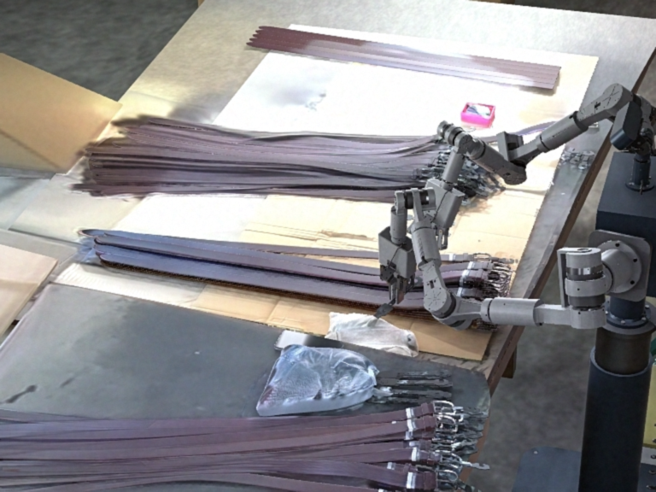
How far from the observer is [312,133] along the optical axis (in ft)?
15.724

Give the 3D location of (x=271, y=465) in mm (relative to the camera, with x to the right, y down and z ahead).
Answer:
(-128, 494, 3428)

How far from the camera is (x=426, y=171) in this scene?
452.7cm

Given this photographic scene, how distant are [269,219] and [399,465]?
1.197 m

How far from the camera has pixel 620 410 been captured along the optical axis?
12.444ft

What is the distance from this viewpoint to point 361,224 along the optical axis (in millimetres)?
4370

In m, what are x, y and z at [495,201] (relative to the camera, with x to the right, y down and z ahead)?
(0.492, -0.131, 4.452)

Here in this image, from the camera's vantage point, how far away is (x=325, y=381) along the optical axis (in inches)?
140.51

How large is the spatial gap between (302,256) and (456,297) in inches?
34.52

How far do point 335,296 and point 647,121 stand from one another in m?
0.925

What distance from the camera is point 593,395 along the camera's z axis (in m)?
3.822

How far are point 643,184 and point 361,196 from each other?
45.35 inches

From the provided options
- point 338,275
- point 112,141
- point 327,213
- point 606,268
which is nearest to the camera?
point 606,268

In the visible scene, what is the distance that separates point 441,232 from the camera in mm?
3853

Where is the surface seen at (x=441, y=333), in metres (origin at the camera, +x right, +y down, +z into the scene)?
(0.293, 0.226, 3.930)

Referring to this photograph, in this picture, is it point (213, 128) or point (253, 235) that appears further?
point (213, 128)

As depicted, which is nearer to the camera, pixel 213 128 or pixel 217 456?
pixel 217 456

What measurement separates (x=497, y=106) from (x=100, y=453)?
6.632ft

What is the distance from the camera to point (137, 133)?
480.8cm

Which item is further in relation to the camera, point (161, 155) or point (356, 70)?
point (356, 70)

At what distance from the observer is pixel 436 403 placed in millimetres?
3594

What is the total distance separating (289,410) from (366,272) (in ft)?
2.084

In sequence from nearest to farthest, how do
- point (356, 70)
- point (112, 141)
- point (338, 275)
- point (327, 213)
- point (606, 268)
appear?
1. point (606, 268)
2. point (338, 275)
3. point (327, 213)
4. point (112, 141)
5. point (356, 70)
